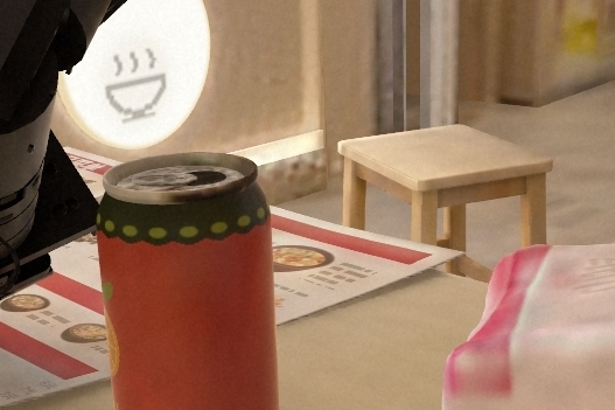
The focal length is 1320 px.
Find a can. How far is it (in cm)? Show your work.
Location: (189, 361)
Opposite edges: (106, 328), (275, 311)
Span in pixels = sqrt((275 - 106)**2 + (328 - 311)**2) = 170 px
True span ~ 6.2 cm
Depth = focal length * true span / span in pixels = 1320 * 6.2 / 170 = 48.1 cm
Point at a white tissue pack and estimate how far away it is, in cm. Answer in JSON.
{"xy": [543, 405], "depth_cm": 34.8}
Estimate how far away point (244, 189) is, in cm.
46.0
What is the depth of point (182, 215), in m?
0.450
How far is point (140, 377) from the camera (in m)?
0.476
